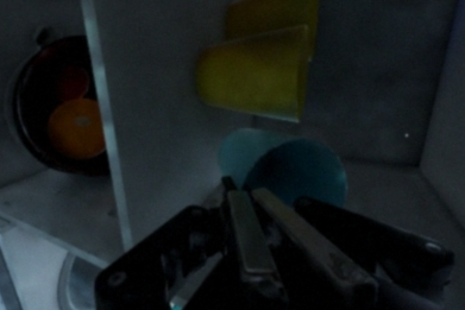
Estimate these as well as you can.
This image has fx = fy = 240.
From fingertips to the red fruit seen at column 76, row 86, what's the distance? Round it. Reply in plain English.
approx 23 cm
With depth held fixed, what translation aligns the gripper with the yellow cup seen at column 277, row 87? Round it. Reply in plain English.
It needs 4 cm to the right and 7 cm up.
